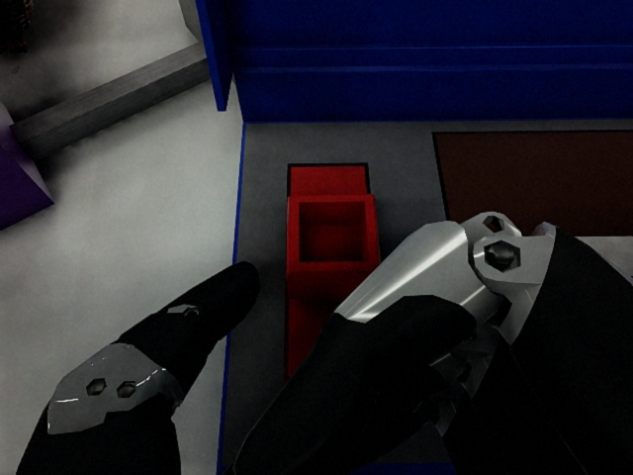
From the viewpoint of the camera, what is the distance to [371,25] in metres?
0.168

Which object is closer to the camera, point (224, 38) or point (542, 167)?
point (224, 38)

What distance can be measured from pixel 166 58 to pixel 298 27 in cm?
11.7

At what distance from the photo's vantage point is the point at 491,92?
0.186 metres

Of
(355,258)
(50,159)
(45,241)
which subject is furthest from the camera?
(50,159)

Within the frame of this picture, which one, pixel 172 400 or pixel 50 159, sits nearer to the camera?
pixel 172 400

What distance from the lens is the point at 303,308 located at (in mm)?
160

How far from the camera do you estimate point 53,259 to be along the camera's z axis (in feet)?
0.707

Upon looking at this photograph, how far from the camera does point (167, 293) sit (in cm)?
20.8

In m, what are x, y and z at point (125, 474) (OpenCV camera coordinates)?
(-0.036, 0.044, 0.086)

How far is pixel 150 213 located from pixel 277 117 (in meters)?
0.082

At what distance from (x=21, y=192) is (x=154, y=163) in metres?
0.061

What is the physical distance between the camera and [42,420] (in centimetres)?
9.7

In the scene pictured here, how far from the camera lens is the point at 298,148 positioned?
19.2cm

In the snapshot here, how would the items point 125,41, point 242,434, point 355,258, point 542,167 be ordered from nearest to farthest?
point 242,434, point 355,258, point 542,167, point 125,41

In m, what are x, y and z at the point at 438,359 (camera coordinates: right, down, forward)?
(0.018, 0.018, 0.067)

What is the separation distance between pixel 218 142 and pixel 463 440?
0.671ft

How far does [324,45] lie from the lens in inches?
6.81

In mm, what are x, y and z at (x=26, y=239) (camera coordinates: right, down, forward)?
(-138, 1, 220)

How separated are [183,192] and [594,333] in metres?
0.212

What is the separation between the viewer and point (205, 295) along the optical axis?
11.9 cm

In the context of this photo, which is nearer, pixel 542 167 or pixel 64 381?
pixel 64 381

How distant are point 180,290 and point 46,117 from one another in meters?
0.116
